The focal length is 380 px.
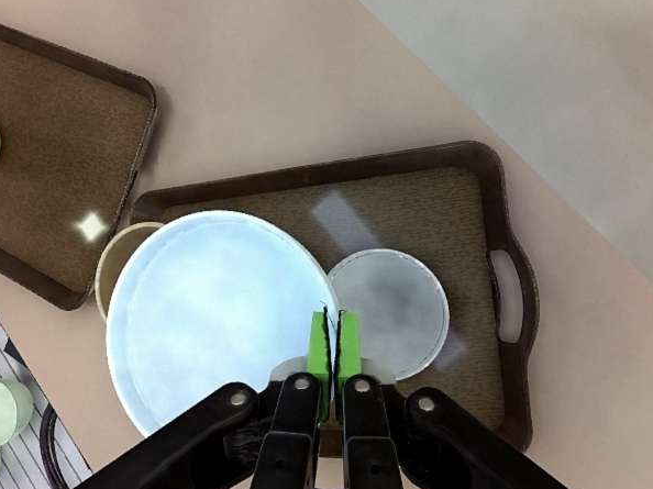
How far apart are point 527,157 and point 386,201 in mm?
1002

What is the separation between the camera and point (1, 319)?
50.3 centimetres

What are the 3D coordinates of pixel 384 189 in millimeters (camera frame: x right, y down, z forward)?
(58, -55, 377)

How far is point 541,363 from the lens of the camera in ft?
1.11

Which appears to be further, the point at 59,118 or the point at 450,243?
the point at 59,118

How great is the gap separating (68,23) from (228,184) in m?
0.33

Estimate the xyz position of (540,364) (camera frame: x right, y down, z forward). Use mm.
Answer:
(195, 109, 339)

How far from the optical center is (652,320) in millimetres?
319

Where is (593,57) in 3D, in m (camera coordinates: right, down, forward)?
(0.804, -0.563, 1.135)

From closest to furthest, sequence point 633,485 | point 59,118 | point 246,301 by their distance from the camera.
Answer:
1. point 246,301
2. point 633,485
3. point 59,118

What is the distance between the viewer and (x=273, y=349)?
208mm

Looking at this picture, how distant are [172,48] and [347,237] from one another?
31.1cm

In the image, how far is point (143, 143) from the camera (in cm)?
42.2

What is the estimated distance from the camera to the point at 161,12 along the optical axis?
1.491 feet

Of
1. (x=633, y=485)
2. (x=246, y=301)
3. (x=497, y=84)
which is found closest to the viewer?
(x=246, y=301)

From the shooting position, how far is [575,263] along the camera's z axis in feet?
1.10

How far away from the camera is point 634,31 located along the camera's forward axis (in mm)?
1110

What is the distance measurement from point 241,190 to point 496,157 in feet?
0.83

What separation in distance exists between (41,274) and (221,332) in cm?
40.2

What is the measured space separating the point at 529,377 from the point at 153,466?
0.35 m

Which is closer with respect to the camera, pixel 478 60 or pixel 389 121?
pixel 389 121

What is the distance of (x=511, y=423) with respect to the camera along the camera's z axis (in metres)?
0.33

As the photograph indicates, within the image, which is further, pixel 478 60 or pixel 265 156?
pixel 478 60
